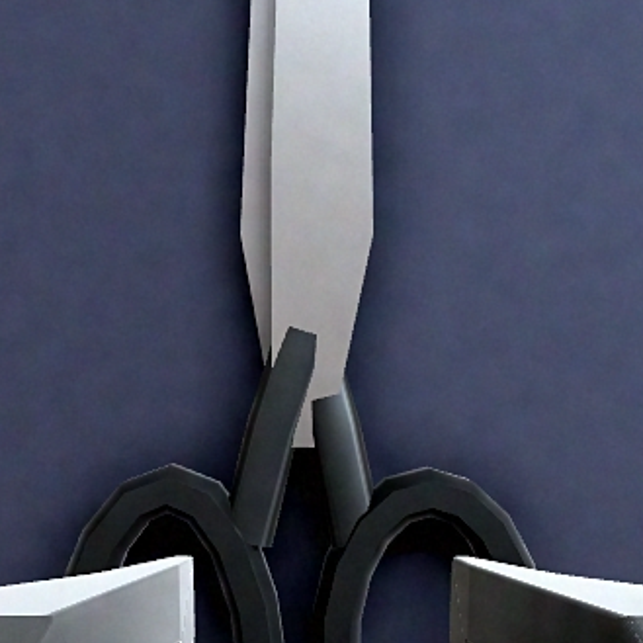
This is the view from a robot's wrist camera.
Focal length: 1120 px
Input: What distance separates the surface at (x=460, y=288) from the camera (m)? Return JSON.
Output: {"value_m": 0.192}
Input: Estimate the distance between the camera and the scissors near (x=325, y=114). (in m) Return JSON.
Output: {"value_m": 0.185}
Input: What's the distance between the surface at (x=321, y=167) and the scissors near (x=325, y=114) (m)? Return JSON.
Output: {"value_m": 0.009}
Input: the depth at the surface at (x=219, y=278) (m)? Return JSON.
Output: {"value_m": 0.191}
Input: Where along the depth axis is the surface at (x=616, y=530), counting from the camera (m)? Return JSON.
Output: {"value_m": 0.190}
Input: What's the distance from my viewpoint to the surface at (x=225, y=270) (m)? Return JSON.
Output: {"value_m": 0.191}
